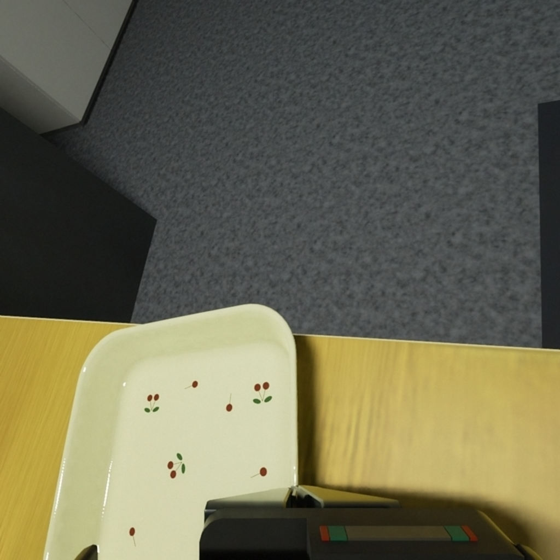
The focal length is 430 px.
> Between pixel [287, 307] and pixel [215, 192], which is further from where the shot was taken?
pixel [215, 192]
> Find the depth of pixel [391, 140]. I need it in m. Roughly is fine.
approximately 1.2m
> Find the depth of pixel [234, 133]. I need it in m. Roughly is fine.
approximately 1.5m
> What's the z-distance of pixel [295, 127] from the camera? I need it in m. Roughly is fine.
approximately 1.4m
